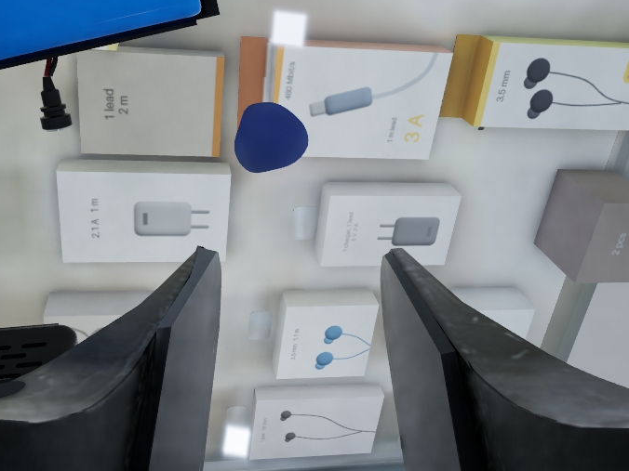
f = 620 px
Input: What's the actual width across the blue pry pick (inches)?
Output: 1 in or so.
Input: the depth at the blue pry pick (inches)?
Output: Approximately 9 in.
